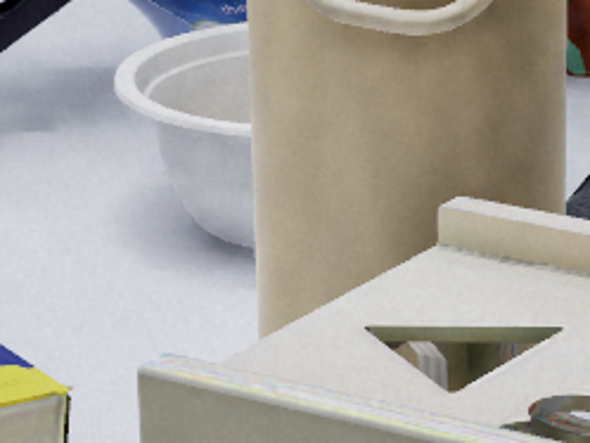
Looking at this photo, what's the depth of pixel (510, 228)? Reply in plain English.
About 808 millimeters.
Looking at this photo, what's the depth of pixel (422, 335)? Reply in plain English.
Roughly 769 millimeters.
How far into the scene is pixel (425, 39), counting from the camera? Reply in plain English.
Approximately 853 millimeters.
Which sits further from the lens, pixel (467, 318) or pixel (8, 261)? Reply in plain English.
Pixel (8, 261) is more distant.
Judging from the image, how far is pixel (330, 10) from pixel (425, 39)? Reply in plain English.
That's roughly 38 millimeters.
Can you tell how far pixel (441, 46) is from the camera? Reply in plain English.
It's 854 millimeters away.
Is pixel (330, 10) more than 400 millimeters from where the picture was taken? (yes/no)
Yes
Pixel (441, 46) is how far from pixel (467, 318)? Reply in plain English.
They're about 108 millimeters apart.
